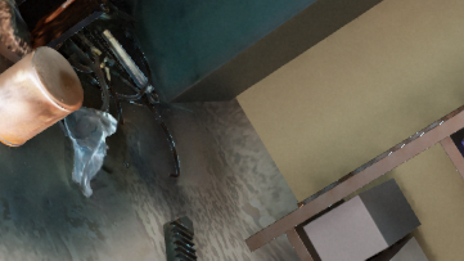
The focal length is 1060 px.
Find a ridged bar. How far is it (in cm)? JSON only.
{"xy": [178, 250], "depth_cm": 199.7}
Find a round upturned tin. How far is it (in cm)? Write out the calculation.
Position in the image: (53, 88)
Edges: (9, 68), (48, 126)
Apparent size = √((48 − 9)² + (126 − 68)²) = 70 px
Physical size ≈ 11.7 cm
Depth = focal length × physical size / apparent size = 1060 × 11.7 / 70 = 177.2 cm
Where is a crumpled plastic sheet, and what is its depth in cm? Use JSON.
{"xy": [88, 124], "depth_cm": 199.0}
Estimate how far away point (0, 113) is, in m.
1.751
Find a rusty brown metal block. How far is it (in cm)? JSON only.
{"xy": [52, 14], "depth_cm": 193.6}
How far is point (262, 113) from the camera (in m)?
2.743
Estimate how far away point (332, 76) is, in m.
2.672
